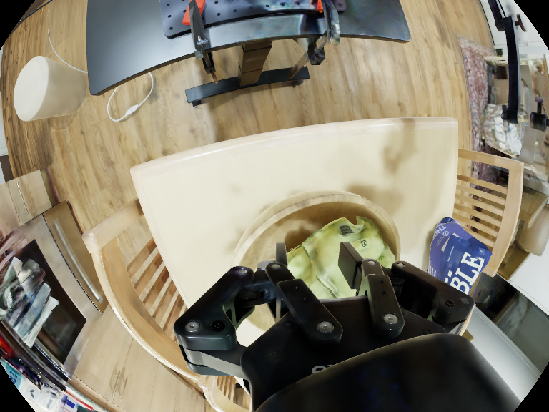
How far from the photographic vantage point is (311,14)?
25.8 cm

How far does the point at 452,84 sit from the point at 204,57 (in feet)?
6.169

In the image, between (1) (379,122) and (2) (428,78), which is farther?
(2) (428,78)

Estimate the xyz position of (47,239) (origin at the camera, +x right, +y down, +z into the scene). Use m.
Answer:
(-1.272, 0.186, 0.730)

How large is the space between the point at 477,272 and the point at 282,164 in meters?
0.443

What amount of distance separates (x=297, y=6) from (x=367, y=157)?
0.983 feet

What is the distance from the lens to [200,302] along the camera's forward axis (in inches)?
3.29

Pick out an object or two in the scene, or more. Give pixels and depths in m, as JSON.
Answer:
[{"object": "chair", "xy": [149, 332], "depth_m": 0.349}]

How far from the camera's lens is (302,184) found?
14.96 inches

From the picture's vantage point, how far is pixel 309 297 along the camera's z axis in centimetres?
8.3

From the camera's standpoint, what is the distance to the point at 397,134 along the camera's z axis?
1.227 ft

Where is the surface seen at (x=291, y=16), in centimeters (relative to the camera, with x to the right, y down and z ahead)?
(2.7, -30.5, 25.7)

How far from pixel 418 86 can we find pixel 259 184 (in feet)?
4.784

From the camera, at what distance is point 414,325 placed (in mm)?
67

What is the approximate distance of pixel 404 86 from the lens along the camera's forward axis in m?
1.085

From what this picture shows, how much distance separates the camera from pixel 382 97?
3.592 feet

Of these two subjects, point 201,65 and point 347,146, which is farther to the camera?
point 201,65

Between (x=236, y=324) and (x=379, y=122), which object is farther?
(x=379, y=122)
